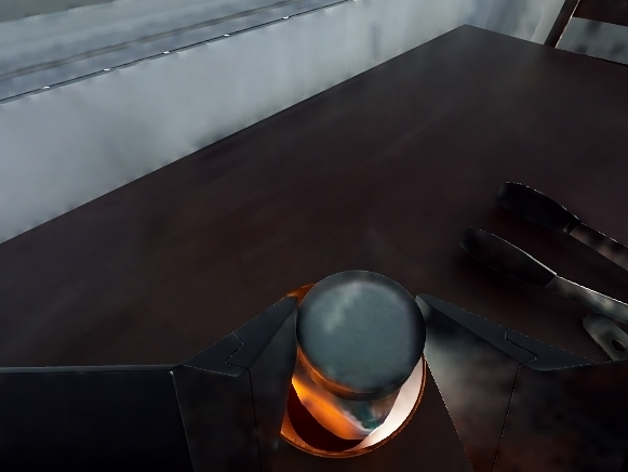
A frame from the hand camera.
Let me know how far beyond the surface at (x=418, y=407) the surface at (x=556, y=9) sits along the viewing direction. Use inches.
32 in
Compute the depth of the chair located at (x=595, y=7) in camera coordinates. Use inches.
26 in
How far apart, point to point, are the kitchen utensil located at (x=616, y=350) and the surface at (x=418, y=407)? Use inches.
6 in
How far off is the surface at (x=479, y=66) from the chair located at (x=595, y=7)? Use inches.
15 in
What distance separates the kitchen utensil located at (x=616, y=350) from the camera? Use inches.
8 in
